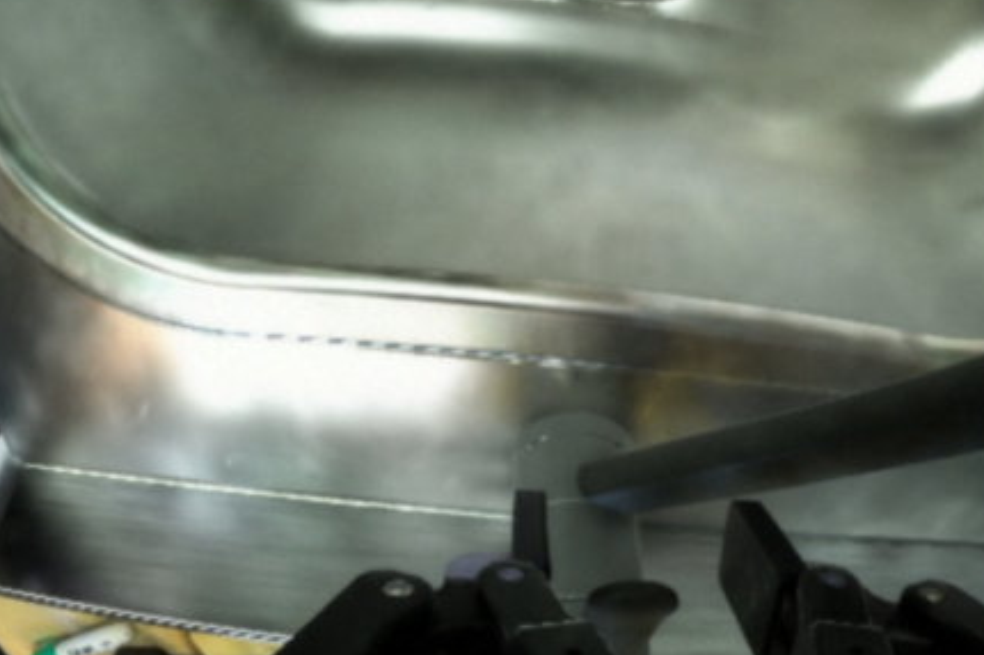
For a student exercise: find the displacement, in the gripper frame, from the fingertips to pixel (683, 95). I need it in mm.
46 mm to the right, 122 mm up, 179 mm forward
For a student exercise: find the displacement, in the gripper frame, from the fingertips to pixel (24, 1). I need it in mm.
184 mm to the left, 151 mm up, 55 mm forward
